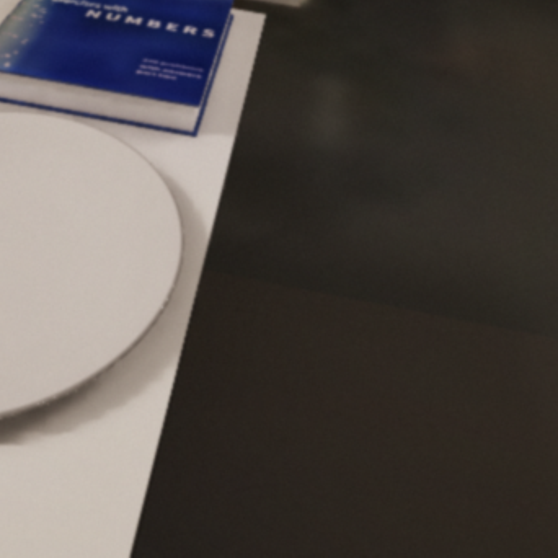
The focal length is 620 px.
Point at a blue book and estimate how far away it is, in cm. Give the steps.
Location: (82, 51)
Edges: (1, 23), (220, 63)
Size in the image = √((220 - 1)² + (63 - 23)²) = 223 px
True size ≈ 21.9 cm
Depth = focal length × true size / size in the image = 620 × 21.9 / 223 = 60.9 cm
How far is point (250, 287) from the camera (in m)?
1.39
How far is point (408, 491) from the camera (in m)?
1.11
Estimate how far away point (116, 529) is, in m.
0.34
